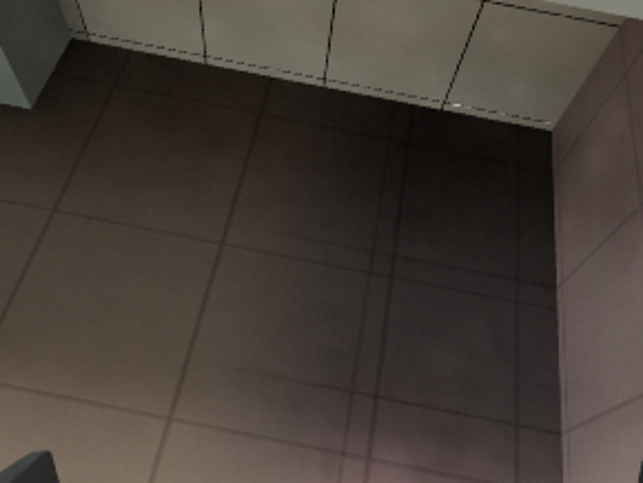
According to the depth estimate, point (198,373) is 96.1cm from the camera.
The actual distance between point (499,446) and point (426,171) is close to 50.6cm.
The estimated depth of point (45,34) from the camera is 115.6cm.
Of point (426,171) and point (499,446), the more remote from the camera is point (426,171).
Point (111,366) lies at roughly 95.5cm from the camera.
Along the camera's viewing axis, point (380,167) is 117.4cm out.
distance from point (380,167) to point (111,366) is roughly 59.1cm
